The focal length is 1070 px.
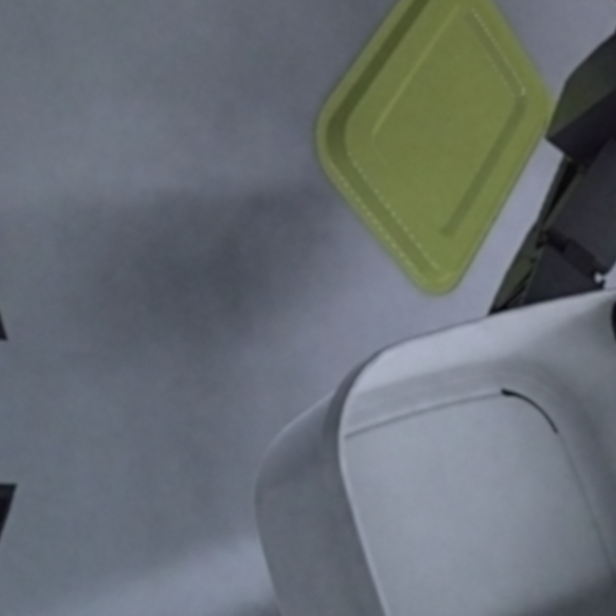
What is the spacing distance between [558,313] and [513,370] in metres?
0.051

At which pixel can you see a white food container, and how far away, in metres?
[491, 544], 0.304 metres

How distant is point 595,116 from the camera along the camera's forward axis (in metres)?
0.360

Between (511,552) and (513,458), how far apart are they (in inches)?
1.12

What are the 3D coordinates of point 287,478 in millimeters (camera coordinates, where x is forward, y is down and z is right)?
(254, 40, -5)

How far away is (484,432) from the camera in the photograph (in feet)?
1.038

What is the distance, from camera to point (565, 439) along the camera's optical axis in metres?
0.329

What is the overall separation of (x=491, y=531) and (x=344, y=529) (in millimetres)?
94

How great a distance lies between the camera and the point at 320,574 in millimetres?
243

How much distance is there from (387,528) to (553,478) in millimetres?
62

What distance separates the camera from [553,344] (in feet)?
1.027

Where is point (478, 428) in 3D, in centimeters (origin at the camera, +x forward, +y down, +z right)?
(31.6, 3.6, 5.1)

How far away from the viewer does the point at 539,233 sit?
1.212 feet

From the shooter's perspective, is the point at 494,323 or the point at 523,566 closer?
the point at 494,323

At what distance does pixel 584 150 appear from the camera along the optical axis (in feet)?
1.227

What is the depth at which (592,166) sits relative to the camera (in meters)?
0.363
